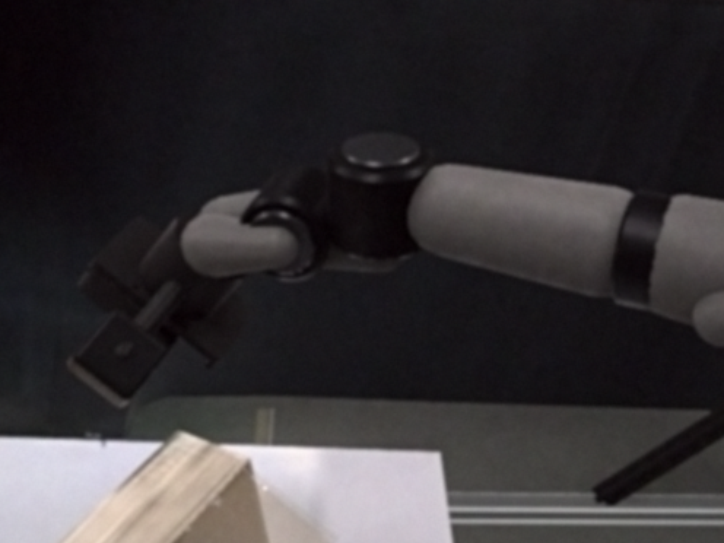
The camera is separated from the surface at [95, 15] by 1.86 m.
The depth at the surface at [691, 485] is 2.28 m.
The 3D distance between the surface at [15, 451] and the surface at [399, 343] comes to 1.20 m.
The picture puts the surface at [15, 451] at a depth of 1.22 m.
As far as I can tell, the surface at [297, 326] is 2.30 m from the camera.
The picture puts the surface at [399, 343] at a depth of 2.34 m.
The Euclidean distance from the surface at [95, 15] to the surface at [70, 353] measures 0.64 m.
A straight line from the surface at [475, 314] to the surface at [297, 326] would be 0.36 m long.
